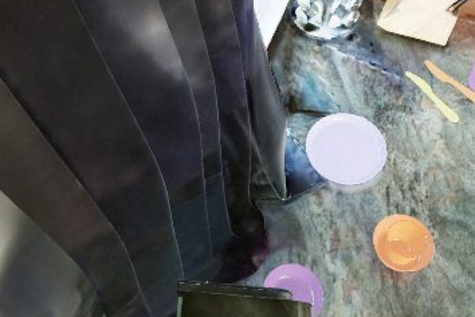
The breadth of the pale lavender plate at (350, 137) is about 0.6 feet.
